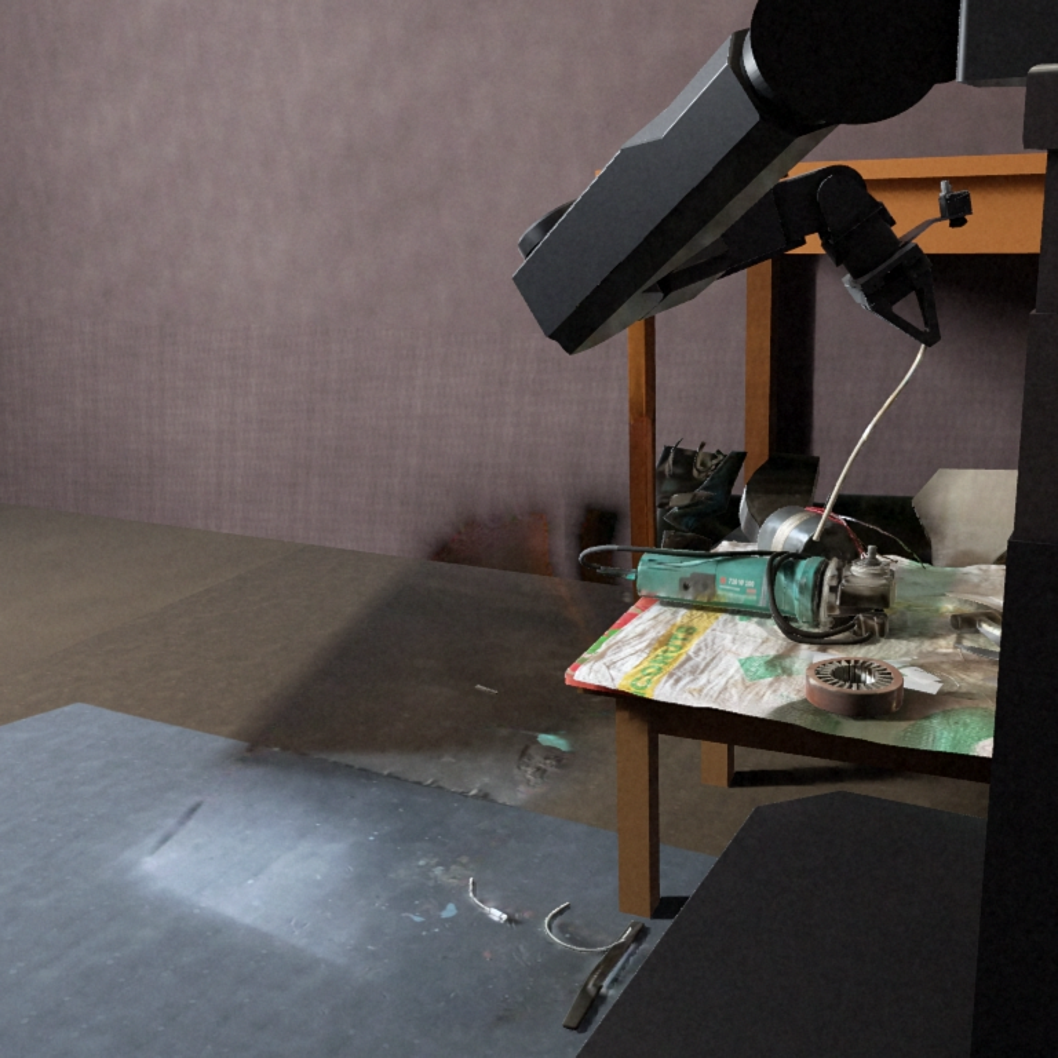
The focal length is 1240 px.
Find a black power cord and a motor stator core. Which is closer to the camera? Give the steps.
Black power cord: pixel (868, 623), depth: about 135.3 cm
Motor stator core: pixel (823, 689), depth: about 117.1 cm
Compare the depths: 117.1 < 135.3
Closer to the camera: motor stator core
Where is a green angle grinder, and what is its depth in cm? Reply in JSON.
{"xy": [846, 588], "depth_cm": 135.9}
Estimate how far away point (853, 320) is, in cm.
214.0
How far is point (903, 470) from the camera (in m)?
2.17
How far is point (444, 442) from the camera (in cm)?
261.7
